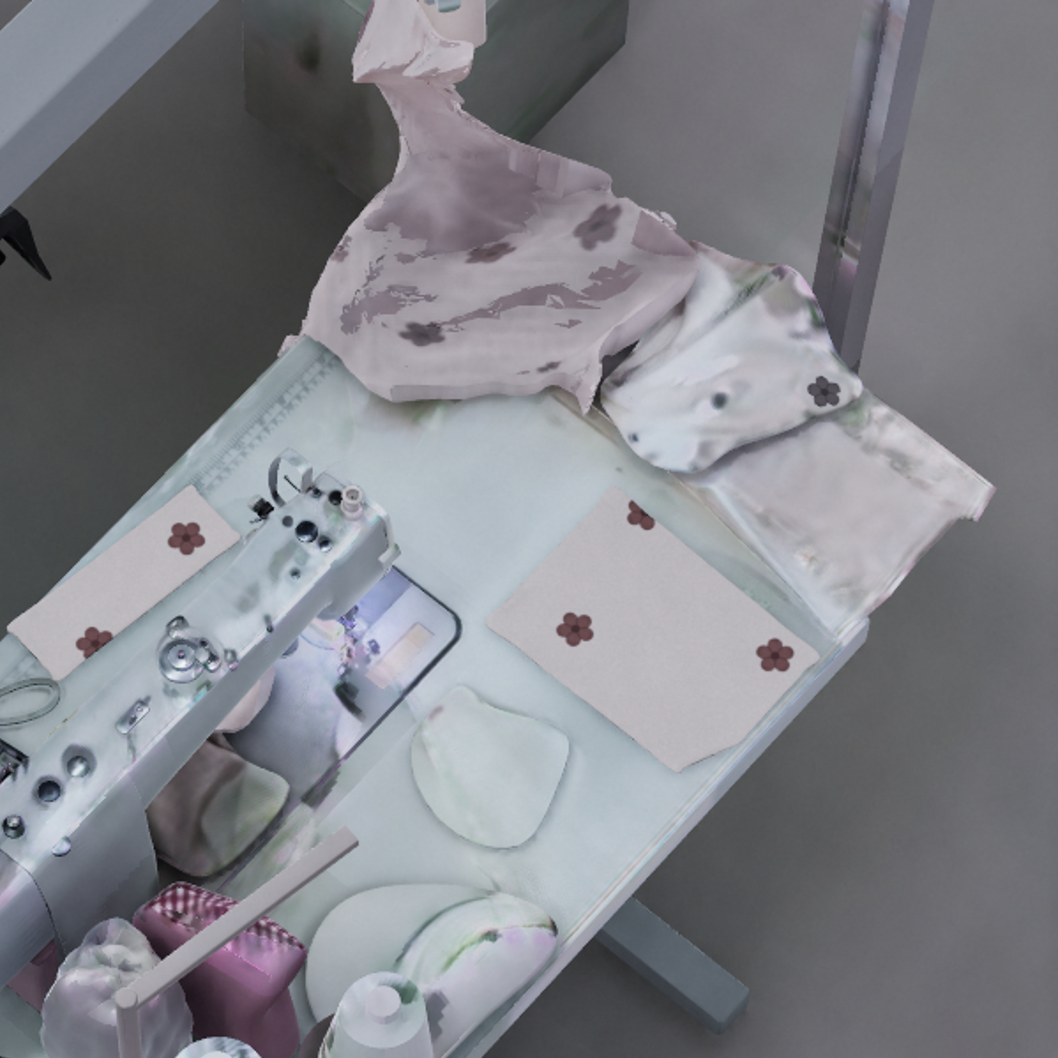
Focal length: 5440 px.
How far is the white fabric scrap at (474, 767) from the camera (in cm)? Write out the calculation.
Real size ≈ 12.6 cm
Opposite edges: (412, 740), (552, 801)
Apparent size = sqrt((552 - 412)^2 + (801 - 740)^2) = 153 px
Depth = focal length * real size / apparent size = 5440 * 12.6 / 153 = 448.0 cm
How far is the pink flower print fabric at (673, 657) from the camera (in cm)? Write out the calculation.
Real size ≈ 22.7 cm
Opposite edges: (549, 554), (755, 725)
Apparent size = sqrt((755 - 549)^2 + (725 - 554)^2) = 268 px
Depth = focal length * real size / apparent size = 5440 * 22.7 / 268 = 460.8 cm
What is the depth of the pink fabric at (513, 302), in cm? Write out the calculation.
Real size ≈ 24.5 cm
Opposite edges: (357, 218), (607, 354)
Apparent size = sqrt((607 - 357)^2 + (354 - 218)^2) = 285 px
Depth = focal length * real size / apparent size = 5440 * 24.5 / 285 = 467.6 cm
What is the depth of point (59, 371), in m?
5.474
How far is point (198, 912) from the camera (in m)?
4.172
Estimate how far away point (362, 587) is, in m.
4.357
